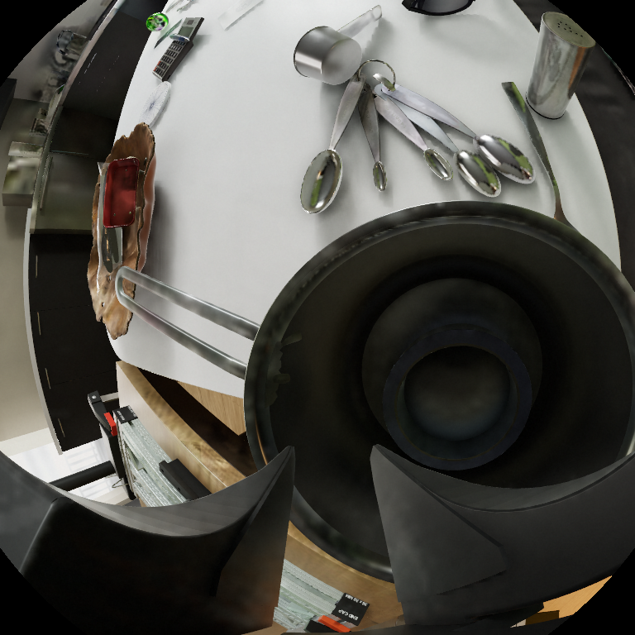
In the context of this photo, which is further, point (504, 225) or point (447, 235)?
point (447, 235)

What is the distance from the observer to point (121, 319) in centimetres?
31.4

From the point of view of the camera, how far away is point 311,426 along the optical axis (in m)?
0.153

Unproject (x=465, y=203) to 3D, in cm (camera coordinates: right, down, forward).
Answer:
(4.1, -3.2, 6.3)

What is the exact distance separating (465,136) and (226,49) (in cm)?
35.7

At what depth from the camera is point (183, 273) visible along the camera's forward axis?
28.7 cm

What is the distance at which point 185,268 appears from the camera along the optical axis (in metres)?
0.285

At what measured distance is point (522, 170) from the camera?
0.383 feet

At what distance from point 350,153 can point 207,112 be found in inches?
8.69

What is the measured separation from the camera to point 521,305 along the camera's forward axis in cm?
13.7

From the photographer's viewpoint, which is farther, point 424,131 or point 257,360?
point 424,131

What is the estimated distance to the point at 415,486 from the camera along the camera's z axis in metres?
0.059

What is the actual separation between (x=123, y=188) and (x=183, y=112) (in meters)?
0.137

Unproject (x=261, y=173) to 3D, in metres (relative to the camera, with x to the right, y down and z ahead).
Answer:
(-0.051, -0.133, 0.221)

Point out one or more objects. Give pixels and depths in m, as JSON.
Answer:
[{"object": "silver cylindrical container", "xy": [541, 109], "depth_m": 0.100}, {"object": "measuring spoons", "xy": [480, 173], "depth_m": 0.131}, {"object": "white round disc", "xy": [151, 114], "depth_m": 0.309}, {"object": "red toy wagon", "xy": [117, 180], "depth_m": 0.270}, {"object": "silver utensil", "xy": [542, 153], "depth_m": 0.110}, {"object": "calculator", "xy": [174, 54], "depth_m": 0.266}]

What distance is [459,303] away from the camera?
0.514ft

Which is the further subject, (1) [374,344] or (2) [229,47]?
(2) [229,47]

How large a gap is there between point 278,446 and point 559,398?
175 millimetres
